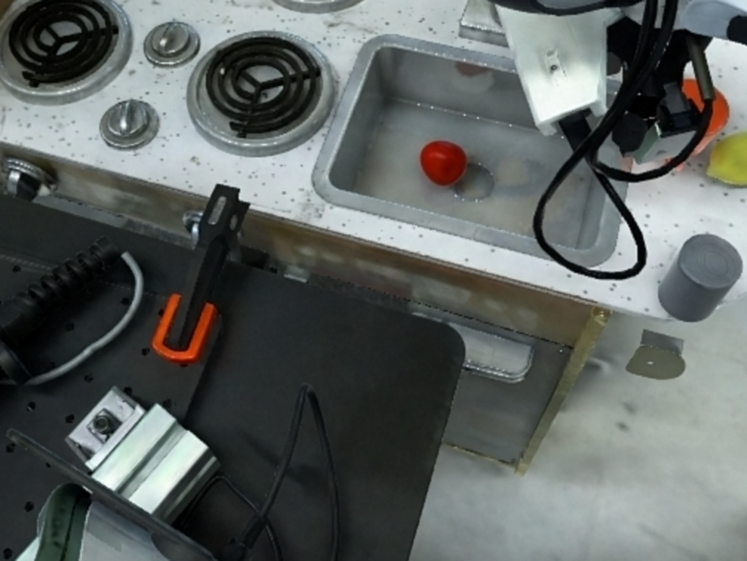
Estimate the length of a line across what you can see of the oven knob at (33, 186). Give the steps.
True size ≈ 4.3 cm
Opposite edges: (4, 178), (50, 191)
Apparent size = √((50 - 4)² + (191 - 178)²) = 48 px
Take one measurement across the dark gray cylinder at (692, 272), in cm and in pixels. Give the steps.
True size ≈ 4.4 cm
Opposite edges: (674, 259), (724, 297)
Apparent size = √((724 - 674)² + (297 - 259)²) = 63 px
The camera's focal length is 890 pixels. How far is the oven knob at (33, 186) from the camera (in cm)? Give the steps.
Distance = focal length · true size / apparent size = 890 · 4.3 / 48 = 79.7 cm
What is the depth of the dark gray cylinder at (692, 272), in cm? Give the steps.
Distance = focal length · true size / apparent size = 890 · 4.4 / 63 = 62.2 cm
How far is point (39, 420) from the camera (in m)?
0.512
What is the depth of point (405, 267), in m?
0.752
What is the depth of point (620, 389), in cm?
121.4
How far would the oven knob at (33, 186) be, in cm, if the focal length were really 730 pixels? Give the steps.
Distance = focal length · true size / apparent size = 730 · 4.3 / 48 = 65.4 cm
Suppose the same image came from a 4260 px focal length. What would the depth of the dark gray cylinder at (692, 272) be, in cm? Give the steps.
Distance = focal length · true size / apparent size = 4260 · 4.4 / 63 = 297.5 cm
